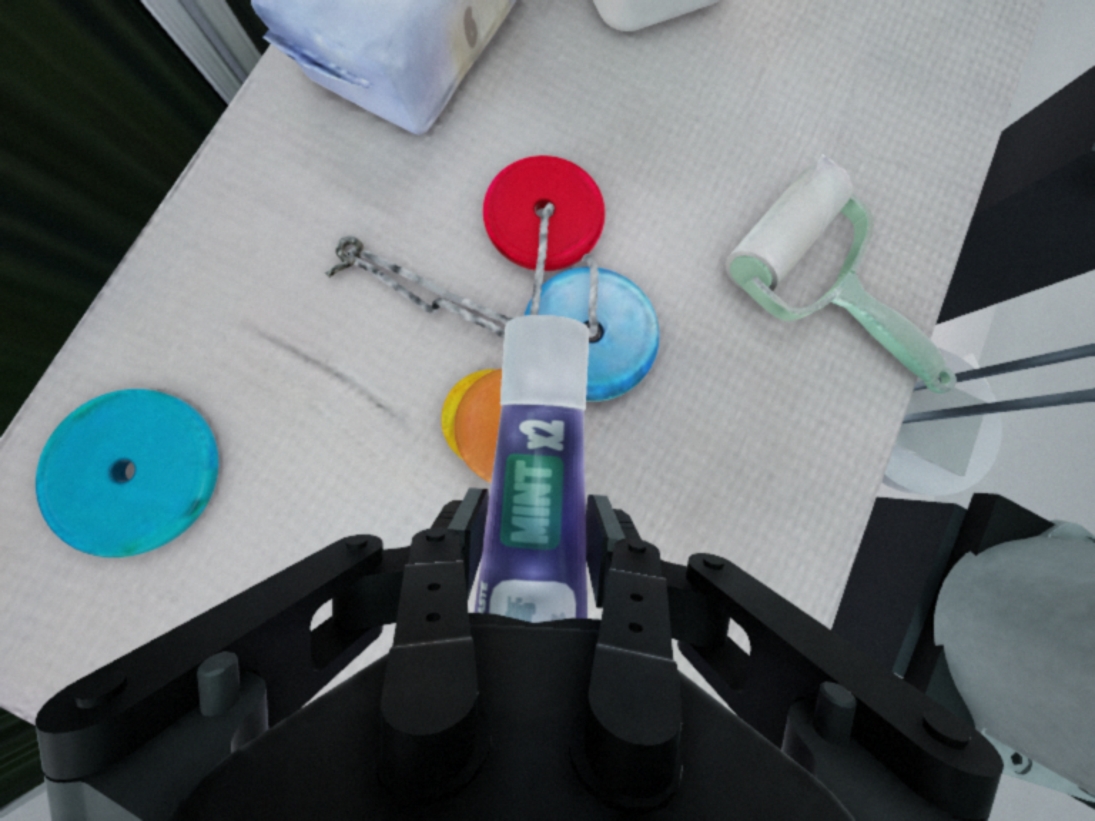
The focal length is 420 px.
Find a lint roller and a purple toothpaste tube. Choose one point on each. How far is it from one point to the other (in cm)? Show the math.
Lint roller: at (792, 213), depth ~ 30.8 cm
Purple toothpaste tube: at (525, 495), depth ~ 13.8 cm
Difference in the image plane ~ 25.8 cm
Depth difference = 30.8 - 13.8 = 17.0 cm
Distance = sqrt(difference in the image plane**2 + depth difference**2) = sqrt(25.8**2 + 17.0**2) = 30.9 cm
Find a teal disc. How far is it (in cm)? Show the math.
Position in the image: (79, 513)
Edge pixels: (127, 389), (127, 557)
Apparent size = 557 - 389 = 168 px
Actual size ~ 11.8 cm
Depth = focal length * actual size / apparent size = 420 * 11.8 / 168 = 29.5 cm
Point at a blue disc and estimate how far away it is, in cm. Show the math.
Position in the image: (635, 347)
Edge pixels: (618, 396), (630, 281)
Apparent size = sqrt((630 - 618)**2 + (396 - 281)**2) = 116 px
Actual size ~ 9.3 cm
Depth = focal length * actual size / apparent size = 420 * 9.3 / 116 = 33.7 cm
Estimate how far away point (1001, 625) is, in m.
0.271
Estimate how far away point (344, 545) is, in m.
0.103
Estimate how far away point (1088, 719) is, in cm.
23.0
